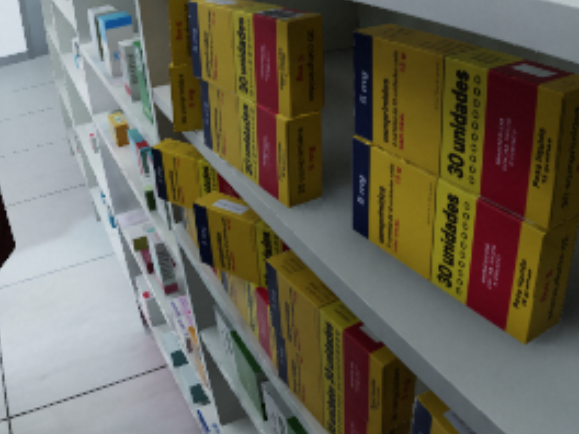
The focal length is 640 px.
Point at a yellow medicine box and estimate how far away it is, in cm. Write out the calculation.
Pixel: (404, 80)
Edges: (450, 181), (488, 48)
Span in pixels = sqrt((488 - 450)**2 + (181 - 48)**2) = 138 px
Actual span ~ 5.6 cm
Depth = focal length * actual span / span in pixels = 640 * 5.6 / 138 = 26.0 cm
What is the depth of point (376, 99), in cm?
28.8
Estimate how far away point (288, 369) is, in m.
0.419
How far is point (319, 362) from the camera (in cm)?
36.4
